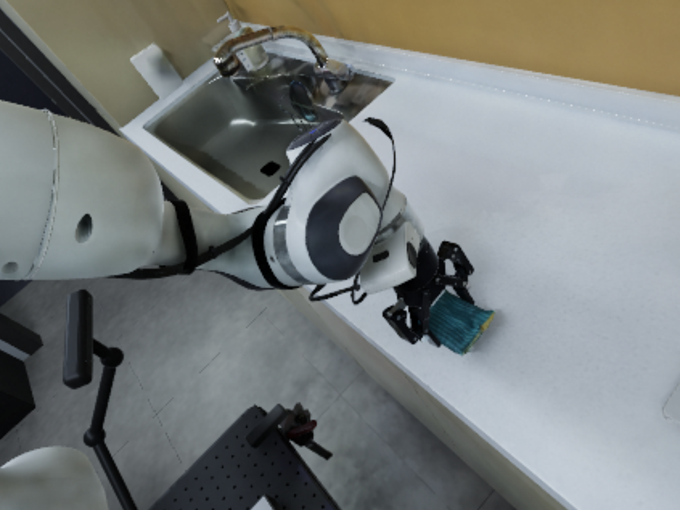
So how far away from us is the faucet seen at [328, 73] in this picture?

1289 millimetres

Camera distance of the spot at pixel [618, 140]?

812 millimetres

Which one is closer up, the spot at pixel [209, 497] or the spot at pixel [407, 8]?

The spot at pixel [209, 497]

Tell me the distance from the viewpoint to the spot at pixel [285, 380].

1846 millimetres

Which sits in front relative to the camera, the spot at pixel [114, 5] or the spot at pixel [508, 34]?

The spot at pixel [508, 34]

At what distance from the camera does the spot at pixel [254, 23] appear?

1771 millimetres

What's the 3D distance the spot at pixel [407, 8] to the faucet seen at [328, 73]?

283 millimetres

